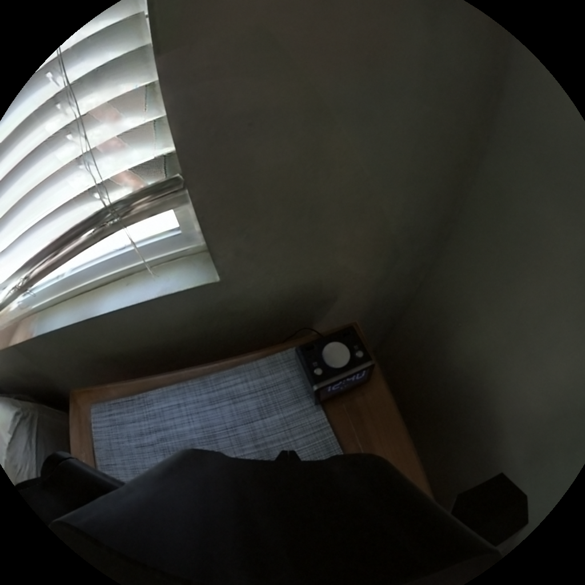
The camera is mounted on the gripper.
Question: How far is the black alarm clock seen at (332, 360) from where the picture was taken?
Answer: About 31.0 cm

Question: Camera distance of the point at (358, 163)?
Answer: About 24.9 cm

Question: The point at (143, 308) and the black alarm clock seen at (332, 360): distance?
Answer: About 31.1 cm

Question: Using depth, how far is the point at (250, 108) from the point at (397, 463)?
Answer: About 49.0 cm

